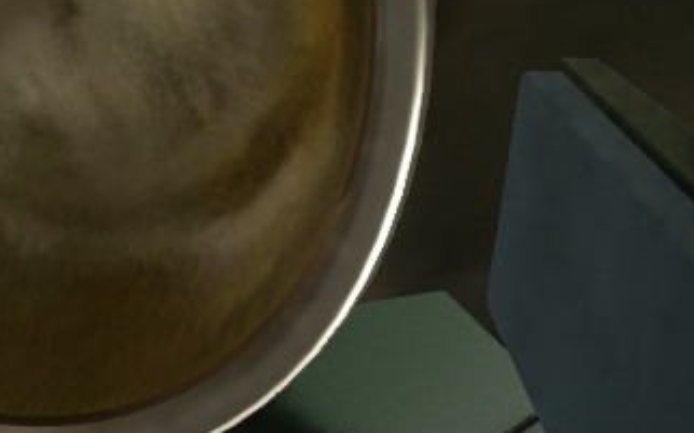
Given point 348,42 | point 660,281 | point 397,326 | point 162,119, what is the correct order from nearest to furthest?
1. point 660,281
2. point 348,42
3. point 162,119
4. point 397,326

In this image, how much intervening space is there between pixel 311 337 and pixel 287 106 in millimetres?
65

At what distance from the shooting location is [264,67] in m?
0.227

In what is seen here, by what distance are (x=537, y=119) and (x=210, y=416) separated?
13.1 centimetres

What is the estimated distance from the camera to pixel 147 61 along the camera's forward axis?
0.241 metres

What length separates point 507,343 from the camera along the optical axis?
0.278 feet

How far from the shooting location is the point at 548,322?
0.074 m

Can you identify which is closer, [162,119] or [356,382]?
[162,119]

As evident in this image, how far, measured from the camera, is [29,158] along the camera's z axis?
0.841ft

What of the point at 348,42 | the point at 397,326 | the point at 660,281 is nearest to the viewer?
the point at 660,281

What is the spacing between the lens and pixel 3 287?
248 millimetres

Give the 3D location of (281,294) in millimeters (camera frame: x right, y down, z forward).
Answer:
(-13, 15, 189)

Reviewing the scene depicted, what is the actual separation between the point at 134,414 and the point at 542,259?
147mm

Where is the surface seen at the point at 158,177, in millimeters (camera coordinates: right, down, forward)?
(-49, -10, 246)

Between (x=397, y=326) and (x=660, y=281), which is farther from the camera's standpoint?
(x=397, y=326)

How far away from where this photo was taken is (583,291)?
68 millimetres

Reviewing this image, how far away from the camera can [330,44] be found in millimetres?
206

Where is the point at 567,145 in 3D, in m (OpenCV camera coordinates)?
(0.016, -0.005, 0.071)

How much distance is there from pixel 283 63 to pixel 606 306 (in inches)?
6.56

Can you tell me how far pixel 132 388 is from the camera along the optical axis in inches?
8.32

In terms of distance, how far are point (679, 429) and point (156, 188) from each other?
0.674 feet

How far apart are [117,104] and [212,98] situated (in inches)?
1.12
